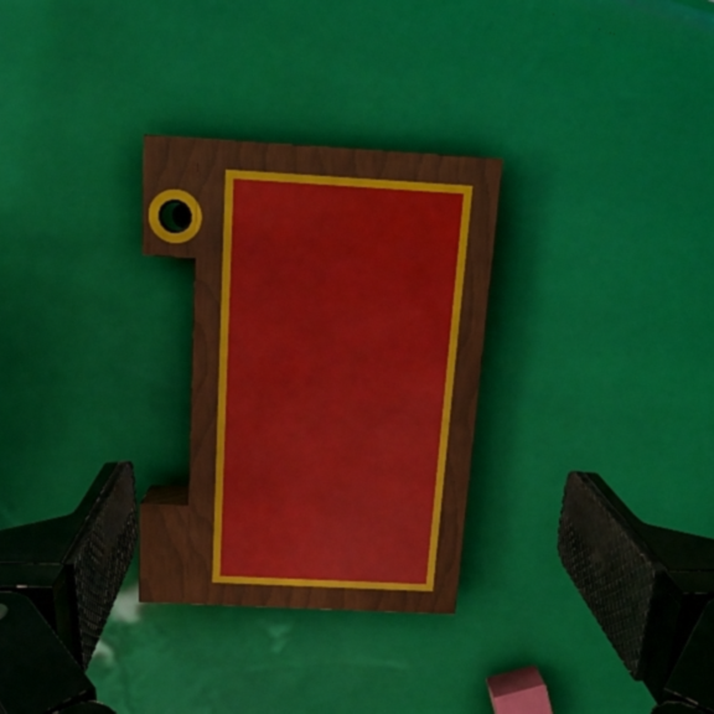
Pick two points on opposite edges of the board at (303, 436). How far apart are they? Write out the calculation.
Physical size ≈ 12.4 cm
Edges: (292, 608), (323, 146)
Size in pixels = √((323 − 292)² + (608 − 146)²) = 463 px
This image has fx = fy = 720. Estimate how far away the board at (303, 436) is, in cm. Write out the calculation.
Depth = focal length × physical size ÷ size in pixels = 720 × 12.4 ÷ 463 = 19.3 cm
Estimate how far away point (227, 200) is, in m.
0.178
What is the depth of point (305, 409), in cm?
18.9
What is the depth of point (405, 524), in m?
0.197
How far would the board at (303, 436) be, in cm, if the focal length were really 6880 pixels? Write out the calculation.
Depth = focal length × physical size ÷ size in pixels = 6880 × 12.4 ÷ 463 = 184.3 cm
